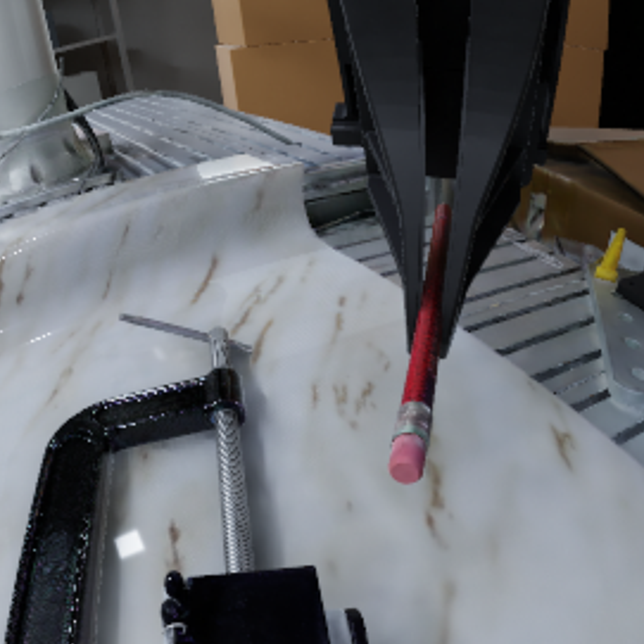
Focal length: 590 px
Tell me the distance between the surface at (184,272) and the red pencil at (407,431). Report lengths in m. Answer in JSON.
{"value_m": 0.502}
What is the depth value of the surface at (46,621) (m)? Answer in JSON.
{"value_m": 0.239}
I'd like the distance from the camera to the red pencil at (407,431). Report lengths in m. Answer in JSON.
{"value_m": 0.118}
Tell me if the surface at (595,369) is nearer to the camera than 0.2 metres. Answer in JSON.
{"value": false}
